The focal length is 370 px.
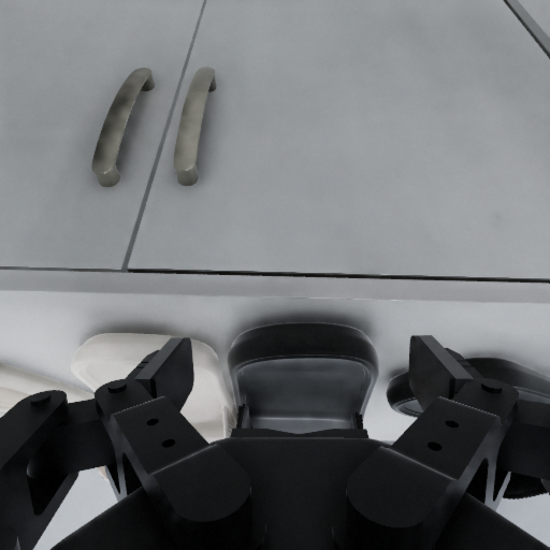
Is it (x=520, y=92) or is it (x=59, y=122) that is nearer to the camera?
(x=59, y=122)

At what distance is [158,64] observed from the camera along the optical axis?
27.2cm

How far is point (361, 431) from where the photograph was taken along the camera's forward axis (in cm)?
8.4

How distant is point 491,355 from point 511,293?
6.2 cm

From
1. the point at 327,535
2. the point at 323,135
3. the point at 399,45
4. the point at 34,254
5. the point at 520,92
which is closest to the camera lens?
the point at 327,535

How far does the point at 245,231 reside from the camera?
184mm

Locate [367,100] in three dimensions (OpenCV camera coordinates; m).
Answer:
(0.063, -0.119, 0.252)

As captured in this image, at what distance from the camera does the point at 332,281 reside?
0.552 feet

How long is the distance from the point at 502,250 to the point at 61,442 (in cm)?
19.5

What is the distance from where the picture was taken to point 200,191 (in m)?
0.199

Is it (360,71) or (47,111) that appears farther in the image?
(360,71)

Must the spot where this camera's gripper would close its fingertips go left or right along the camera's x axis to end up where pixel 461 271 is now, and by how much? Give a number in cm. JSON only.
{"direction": "right", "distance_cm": 7.7}

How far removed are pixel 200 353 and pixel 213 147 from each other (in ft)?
0.393

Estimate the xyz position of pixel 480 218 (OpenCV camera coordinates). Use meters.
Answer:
(0.107, -0.029, 0.193)

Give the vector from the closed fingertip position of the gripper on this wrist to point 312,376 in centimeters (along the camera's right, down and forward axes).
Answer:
(1.1, 2.5, 5.7)

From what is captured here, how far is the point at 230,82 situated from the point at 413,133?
0.130 m

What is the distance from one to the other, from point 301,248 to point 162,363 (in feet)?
0.284

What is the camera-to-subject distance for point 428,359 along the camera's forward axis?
0.122m

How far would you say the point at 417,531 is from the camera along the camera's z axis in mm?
50

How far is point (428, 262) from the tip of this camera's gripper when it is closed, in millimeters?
77

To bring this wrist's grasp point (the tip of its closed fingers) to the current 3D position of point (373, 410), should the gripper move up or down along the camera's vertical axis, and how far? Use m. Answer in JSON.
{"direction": "down", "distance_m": 0.085}

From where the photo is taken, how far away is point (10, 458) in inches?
3.01

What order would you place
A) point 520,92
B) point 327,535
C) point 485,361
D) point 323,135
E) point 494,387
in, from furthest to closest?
point 520,92 → point 323,135 → point 485,361 → point 494,387 → point 327,535

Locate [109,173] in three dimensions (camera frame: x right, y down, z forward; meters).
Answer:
(-0.086, -0.053, 0.192)

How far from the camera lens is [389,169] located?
0.699 feet

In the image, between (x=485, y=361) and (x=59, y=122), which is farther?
(x=59, y=122)

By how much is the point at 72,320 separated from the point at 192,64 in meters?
0.202
